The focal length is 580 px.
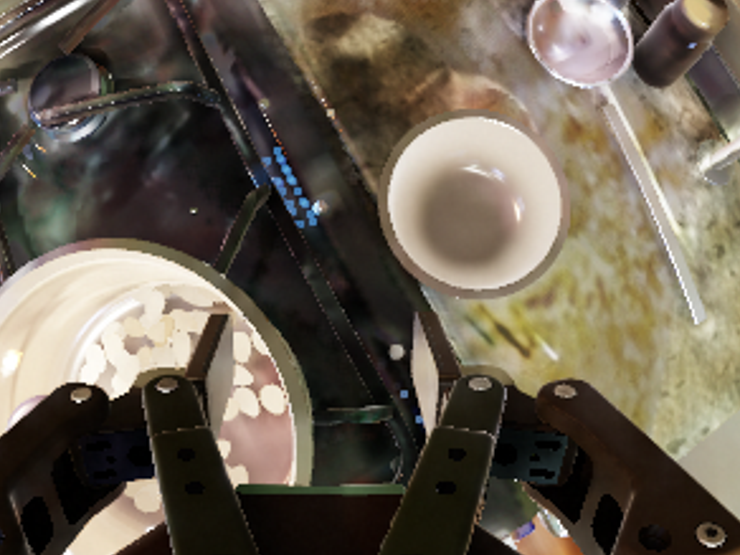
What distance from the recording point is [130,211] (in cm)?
42.3

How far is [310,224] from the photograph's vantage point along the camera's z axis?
412 mm

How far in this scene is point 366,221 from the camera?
40.6cm

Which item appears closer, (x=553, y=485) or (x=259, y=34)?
(x=553, y=485)

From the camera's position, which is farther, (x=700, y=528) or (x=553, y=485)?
(x=553, y=485)

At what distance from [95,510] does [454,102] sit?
1.265 ft

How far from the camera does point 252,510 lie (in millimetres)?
91

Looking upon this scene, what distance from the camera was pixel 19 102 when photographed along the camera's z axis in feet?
1.42

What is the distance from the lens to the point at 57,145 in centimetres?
42.0

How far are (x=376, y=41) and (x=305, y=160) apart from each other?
116 millimetres

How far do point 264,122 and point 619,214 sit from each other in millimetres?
277

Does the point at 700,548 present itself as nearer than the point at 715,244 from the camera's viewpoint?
Yes

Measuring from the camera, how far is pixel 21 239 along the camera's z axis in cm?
42.0

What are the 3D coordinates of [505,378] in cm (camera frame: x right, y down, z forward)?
(3.2, 2.4, 13.6)

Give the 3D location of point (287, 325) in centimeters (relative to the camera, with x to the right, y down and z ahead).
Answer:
(-5.8, 3.5, 41.2)

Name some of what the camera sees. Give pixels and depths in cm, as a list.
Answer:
- stove grate (282, 214): 38.7 cm
- deep round bowl (480, 186): 41.7 cm
- dark spice jar (708, 13): 33.4 cm

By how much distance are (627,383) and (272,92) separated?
0.34 meters

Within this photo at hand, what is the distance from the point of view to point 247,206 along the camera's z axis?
0.36 m
